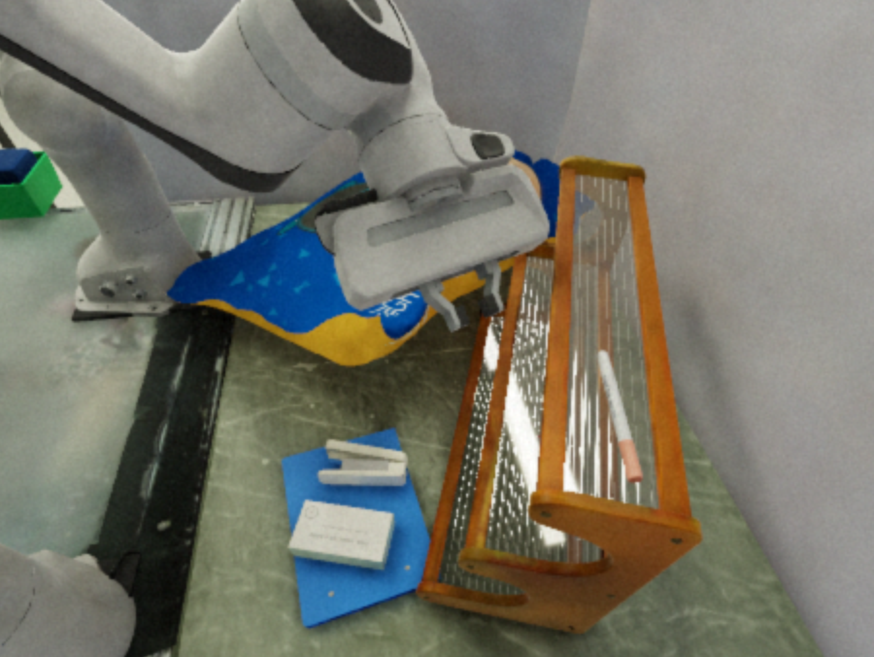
Let me know whether the small white box at (336, 545) exceeds 10 cm in width.
=> No.
So how long's the small white box at (336, 545)? Use cm.
=> 11.4 cm.
quick check: the small white box at (336, 545) or the brown wooden shelf rack at (500, 523) closer to cam?
=> The brown wooden shelf rack.
Report the point-to-point distance between the brown wooden shelf rack at (500, 523) and the small white box at (336, 545). Use cm.
=> 20.8 cm.
Find the depth of the small cream stapler at (375, 461). Use cm.
=> 60.6 cm.
